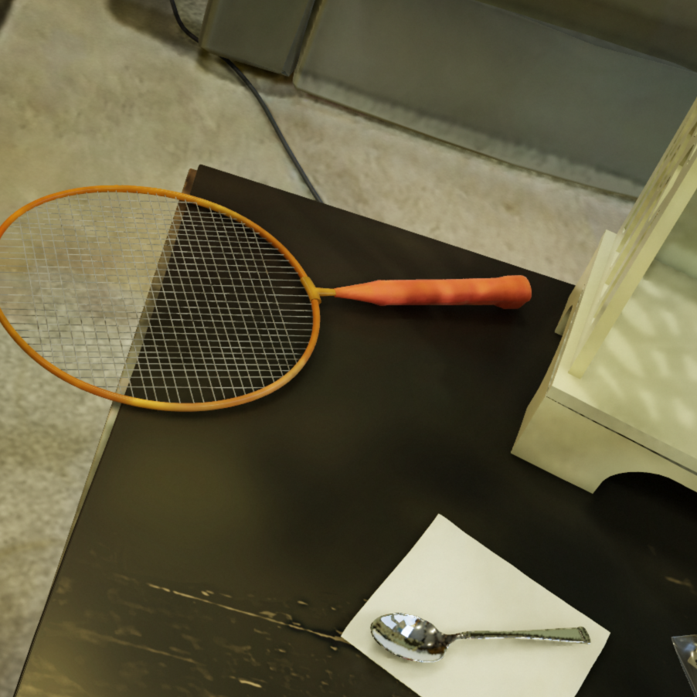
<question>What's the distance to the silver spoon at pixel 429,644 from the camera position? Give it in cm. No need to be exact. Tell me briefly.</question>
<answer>Close to 102 cm.</answer>
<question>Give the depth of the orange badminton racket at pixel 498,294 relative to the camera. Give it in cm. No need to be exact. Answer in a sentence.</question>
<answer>It's about 132 cm away.</answer>
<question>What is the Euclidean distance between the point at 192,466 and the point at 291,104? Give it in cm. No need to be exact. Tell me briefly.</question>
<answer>Estimated: 127 cm.</answer>
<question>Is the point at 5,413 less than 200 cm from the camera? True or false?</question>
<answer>True.</answer>
